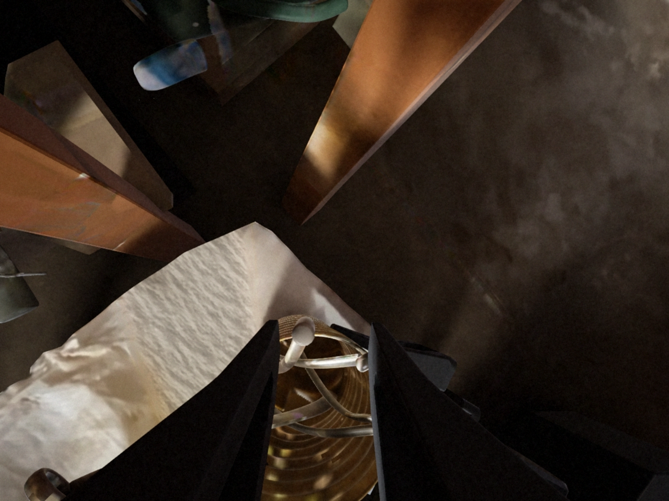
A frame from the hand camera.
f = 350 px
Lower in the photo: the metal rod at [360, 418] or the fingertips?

The metal rod at [360, 418].

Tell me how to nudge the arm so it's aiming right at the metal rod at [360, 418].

Right: 0.017 metres, then down: 0.101 metres.

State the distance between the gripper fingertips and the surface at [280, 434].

Roughly 0.193 metres.

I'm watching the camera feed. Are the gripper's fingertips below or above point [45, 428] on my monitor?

Above.

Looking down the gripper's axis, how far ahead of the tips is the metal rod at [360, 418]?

Roughly 0.038 metres.

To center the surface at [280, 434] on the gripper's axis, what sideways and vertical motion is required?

Left: 0.037 metres, then down: 0.175 metres.

